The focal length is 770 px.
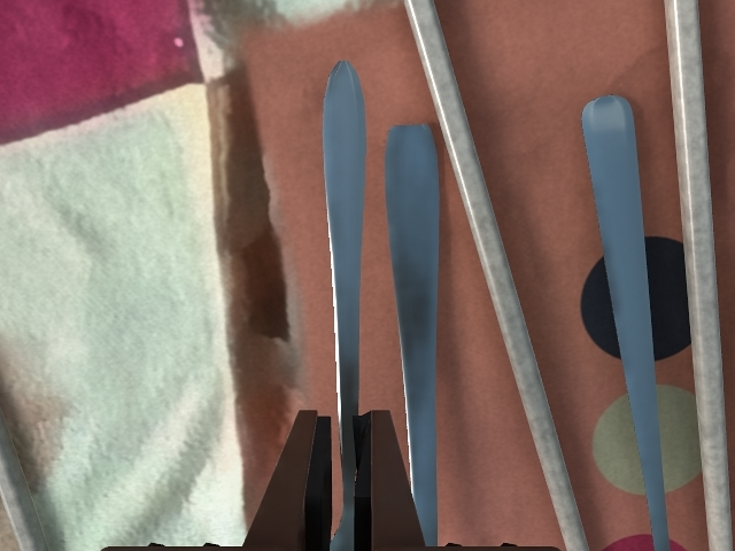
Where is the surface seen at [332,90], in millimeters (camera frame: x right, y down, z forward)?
(-7, -38, 157)

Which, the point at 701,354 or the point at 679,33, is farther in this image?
the point at 701,354

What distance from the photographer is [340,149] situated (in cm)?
15.9

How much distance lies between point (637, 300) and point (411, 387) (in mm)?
65

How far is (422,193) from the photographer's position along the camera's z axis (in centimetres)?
20.2

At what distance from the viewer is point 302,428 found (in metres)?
0.16

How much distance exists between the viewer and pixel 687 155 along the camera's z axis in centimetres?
19.6

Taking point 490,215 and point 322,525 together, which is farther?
point 490,215

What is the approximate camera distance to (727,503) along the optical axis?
0.734ft

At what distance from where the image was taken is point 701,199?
7.82 inches

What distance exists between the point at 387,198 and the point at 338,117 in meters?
0.05

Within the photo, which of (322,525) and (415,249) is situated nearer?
(322,525)

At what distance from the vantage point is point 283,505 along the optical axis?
0.13 meters

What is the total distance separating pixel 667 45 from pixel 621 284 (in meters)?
0.06

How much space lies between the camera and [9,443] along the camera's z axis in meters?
0.22

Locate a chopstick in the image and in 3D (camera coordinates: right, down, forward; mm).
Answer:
(549, 452), at (52, 50, 219)

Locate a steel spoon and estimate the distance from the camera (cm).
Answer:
(634, 307), 20.7 cm

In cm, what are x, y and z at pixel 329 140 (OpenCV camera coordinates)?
(-0.8, -2.8, 15.9)

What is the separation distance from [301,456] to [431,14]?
10.9 cm
